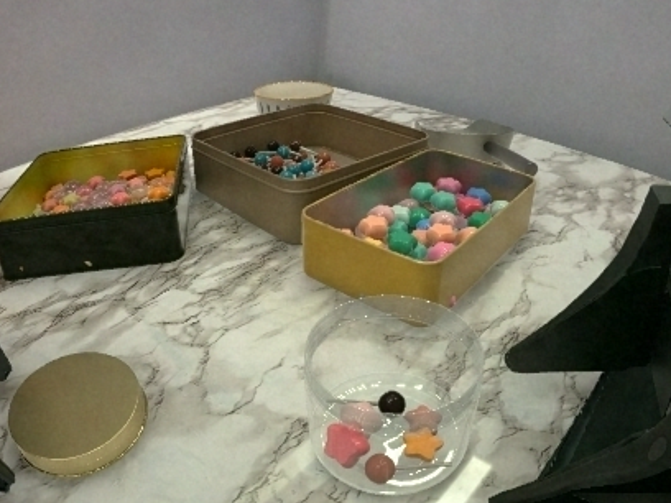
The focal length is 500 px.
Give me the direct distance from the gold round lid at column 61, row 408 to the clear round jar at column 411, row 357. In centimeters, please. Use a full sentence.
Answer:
The segment joining the gold round lid at column 61, row 408 and the clear round jar at column 411, row 357 has a length of 19.8 cm.
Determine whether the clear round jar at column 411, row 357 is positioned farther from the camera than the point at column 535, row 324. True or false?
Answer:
False
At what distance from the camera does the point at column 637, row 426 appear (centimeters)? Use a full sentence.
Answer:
The range from the camera to the point at column 637, row 426 is 23.3 cm.
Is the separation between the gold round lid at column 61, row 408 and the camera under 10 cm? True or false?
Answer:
False
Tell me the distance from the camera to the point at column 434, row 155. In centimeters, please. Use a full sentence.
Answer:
The point at column 434, row 155 sits 47.8 cm from the camera.
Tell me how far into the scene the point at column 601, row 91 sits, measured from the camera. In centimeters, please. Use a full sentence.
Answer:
The estimated depth of the point at column 601, row 91 from the camera is 63.8 cm.
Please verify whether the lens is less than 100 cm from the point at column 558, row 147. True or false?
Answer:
True
